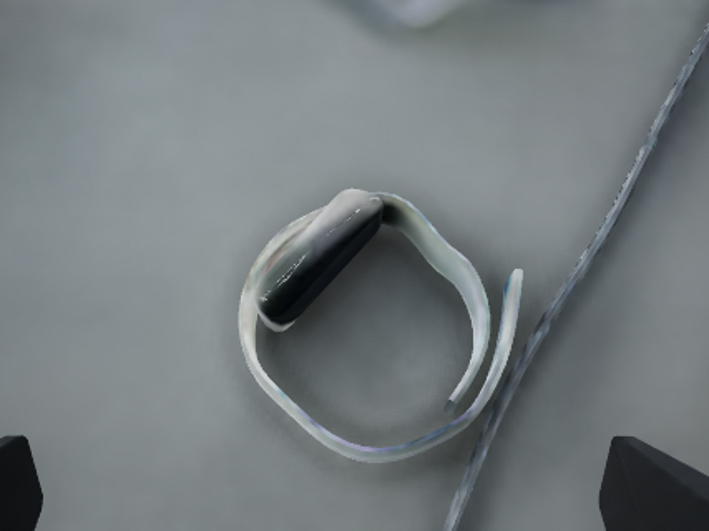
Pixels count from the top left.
**Question:** The cable @ (686,73) vs the wristband @ (314,239), which is nearer the lens?
A. the cable
B. the wristband
**Answer:** B.

**Question:** How far does the camera sit from the point at (293,226)?
A. 7.9 cm
B. 16.1 cm
C. 11.3 cm
D. 5.6 cm
**Answer:** B.

**Question:** I want to know how far the point at (410,226) is from the camera.
A. 16.9 cm
B. 10.0 cm
C. 48.3 cm
D. 28.6 cm
**Answer:** A.

**Question:** Work out how far the wristband @ (314,239) is from the point at (293,226).
**Answer:** 0.8 cm.

**Question:** How far away from the viewer does the point at (279,324) sit?
A. 15.8 cm
B. 70.0 cm
C. 33.3 cm
**Answer:** A.

**Question:** Does the point at (482,445) appear deeper in the image than the point at (628,193)?
A. Yes
B. No
**Answer:** B.

**Question:** Report the depth value at the point at (289,271).
A. 8.9 cm
B. 26.7 cm
C. 15.4 cm
D. 46.4 cm
**Answer:** C.

